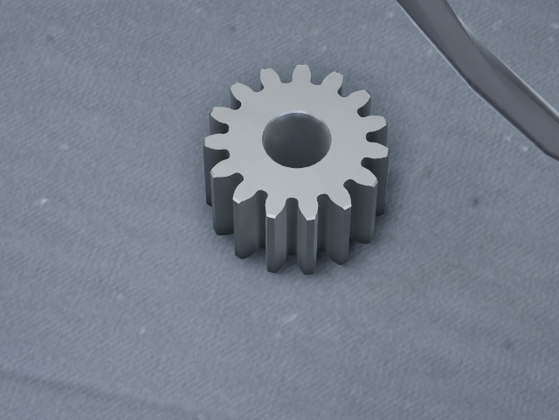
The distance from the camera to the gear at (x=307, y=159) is 46.2 cm.
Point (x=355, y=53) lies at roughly 48.6 cm from the camera.
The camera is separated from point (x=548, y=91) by 48.0 cm.
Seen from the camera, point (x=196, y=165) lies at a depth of 46.8 cm.
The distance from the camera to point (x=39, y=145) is 47.1 cm.
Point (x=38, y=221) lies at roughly 46.0 cm from the camera.
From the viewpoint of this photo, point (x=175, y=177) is 46.7 cm away.
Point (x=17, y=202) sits 46.3 cm from the camera.
